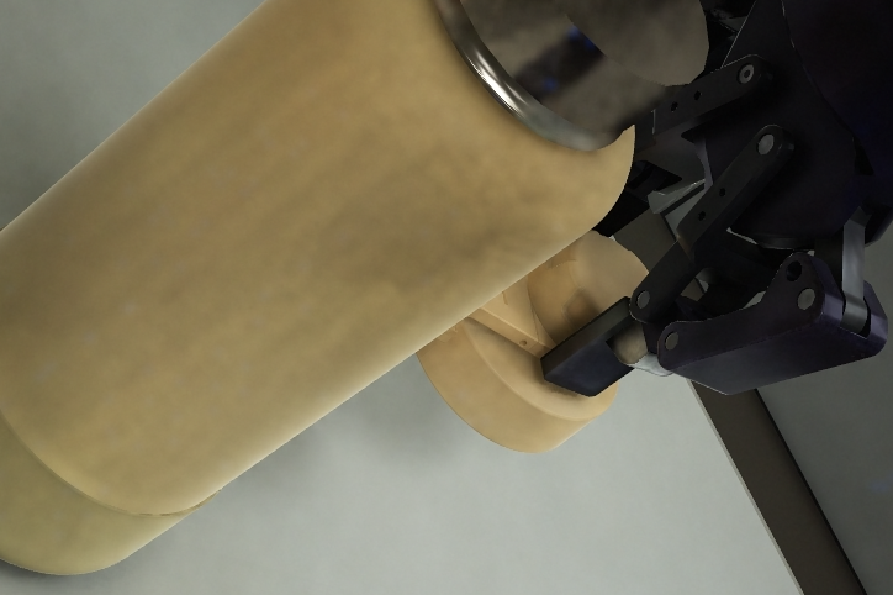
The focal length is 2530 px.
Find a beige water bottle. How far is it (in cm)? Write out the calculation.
Location: (279, 212)
Edge pixels: (187, 69), (397, 364)
Apparent size = √((397 - 187)² + (364 - 69)²) = 362 px
True size ≈ 8.7 cm
Depth = focal length × true size / apparent size = 2530 × 8.7 / 362 = 60.8 cm
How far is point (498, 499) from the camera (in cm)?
84.3
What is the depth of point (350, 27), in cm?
56.1
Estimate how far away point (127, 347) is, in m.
0.618
